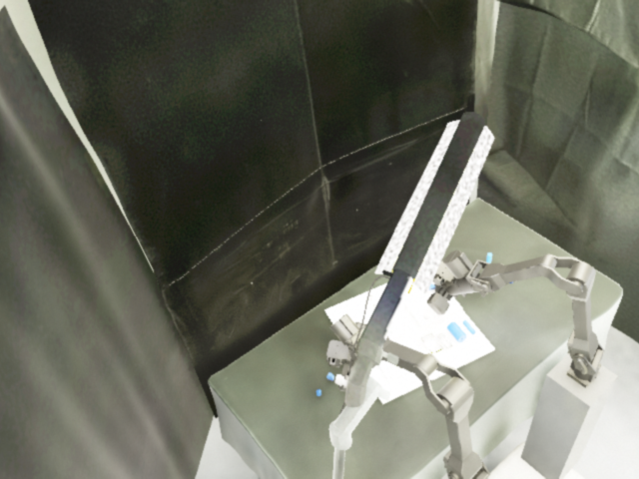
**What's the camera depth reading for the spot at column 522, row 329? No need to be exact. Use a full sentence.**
Along the camera's viewing axis, the spot at column 522, row 329 is 6 feet out.

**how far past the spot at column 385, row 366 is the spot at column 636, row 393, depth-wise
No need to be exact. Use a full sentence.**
Relative to the camera, the spot at column 636, row 393 is deeper than the spot at column 385, row 366 by 2 feet.

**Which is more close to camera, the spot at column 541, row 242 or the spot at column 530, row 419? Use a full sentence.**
Of the two, the spot at column 541, row 242 and the spot at column 530, row 419, the one nearest the camera is the spot at column 541, row 242.

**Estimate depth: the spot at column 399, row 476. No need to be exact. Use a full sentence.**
The spot at column 399, row 476 is at a depth of 5 feet.

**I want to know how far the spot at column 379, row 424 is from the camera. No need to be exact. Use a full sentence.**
The camera is separated from the spot at column 379, row 424 by 6 feet.

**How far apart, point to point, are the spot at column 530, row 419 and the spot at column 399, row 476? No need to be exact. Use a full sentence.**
From the spot at column 530, row 419 to the spot at column 399, row 476 it is 4 feet.

